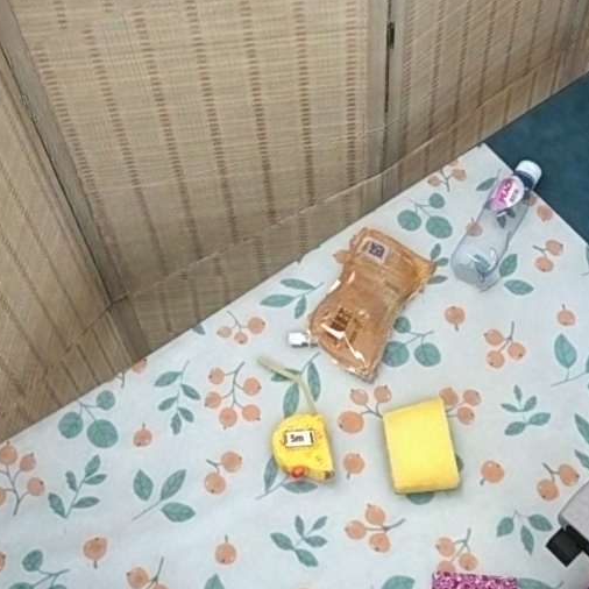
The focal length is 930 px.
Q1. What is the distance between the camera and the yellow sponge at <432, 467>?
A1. roughly 100.0 centimetres

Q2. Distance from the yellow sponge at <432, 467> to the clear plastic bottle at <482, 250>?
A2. roughly 27.2 centimetres

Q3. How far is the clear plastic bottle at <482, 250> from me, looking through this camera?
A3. roughly 110.9 centimetres

